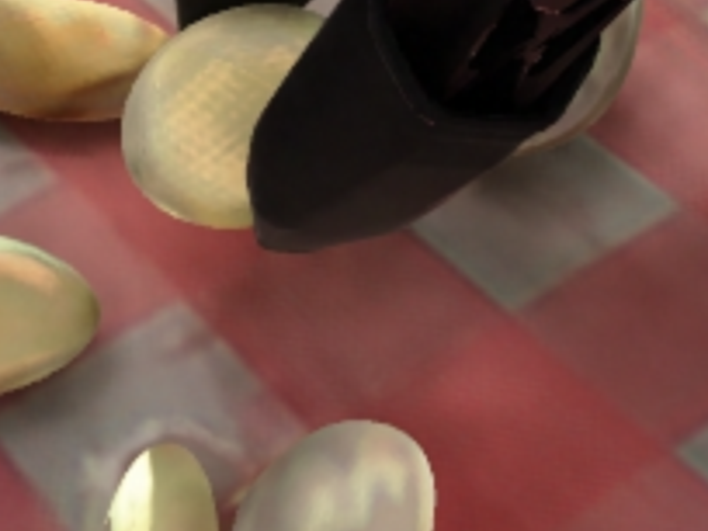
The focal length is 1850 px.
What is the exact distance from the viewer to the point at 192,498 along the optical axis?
211mm

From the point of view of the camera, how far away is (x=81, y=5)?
275 millimetres

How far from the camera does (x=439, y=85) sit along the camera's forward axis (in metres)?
0.19

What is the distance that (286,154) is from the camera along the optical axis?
206mm

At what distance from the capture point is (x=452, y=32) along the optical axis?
0.19m

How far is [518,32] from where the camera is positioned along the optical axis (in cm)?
19.0

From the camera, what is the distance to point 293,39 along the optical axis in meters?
0.23

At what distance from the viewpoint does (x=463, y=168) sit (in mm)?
205
